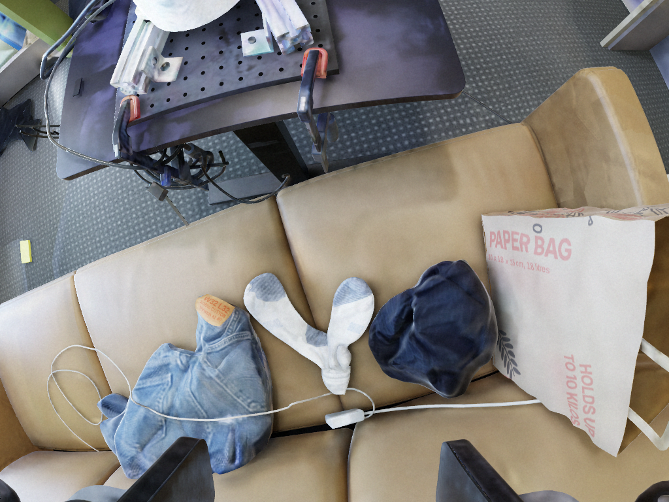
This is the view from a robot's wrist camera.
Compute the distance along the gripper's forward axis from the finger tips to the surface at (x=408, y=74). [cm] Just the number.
26.4
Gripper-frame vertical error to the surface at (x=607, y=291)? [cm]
up by 3.0
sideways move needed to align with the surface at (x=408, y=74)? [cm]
right by 9.2
